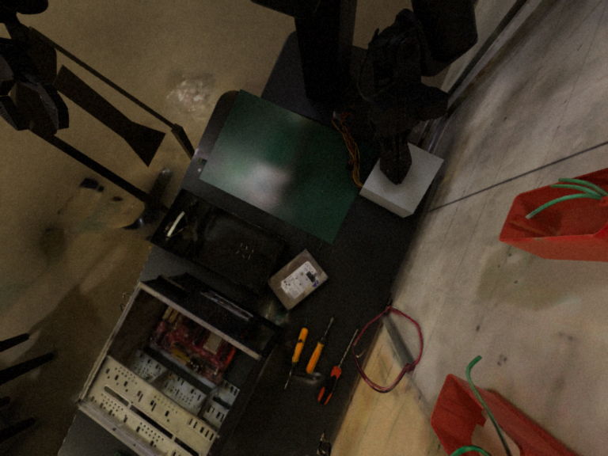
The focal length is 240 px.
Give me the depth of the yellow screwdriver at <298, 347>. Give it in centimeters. Approximately 63.0 cm
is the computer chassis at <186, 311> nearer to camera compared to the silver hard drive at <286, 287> Yes
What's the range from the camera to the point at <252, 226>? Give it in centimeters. Approximately 68.1 cm
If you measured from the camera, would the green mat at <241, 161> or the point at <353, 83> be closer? The green mat at <241, 161>
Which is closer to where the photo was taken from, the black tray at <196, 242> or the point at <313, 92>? The black tray at <196, 242>
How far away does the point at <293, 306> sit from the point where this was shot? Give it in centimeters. Approximately 63.4 cm
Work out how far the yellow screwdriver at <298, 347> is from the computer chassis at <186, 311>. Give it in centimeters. Approximately 29.6 cm
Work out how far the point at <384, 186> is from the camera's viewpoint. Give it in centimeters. Approximately 58.0 cm
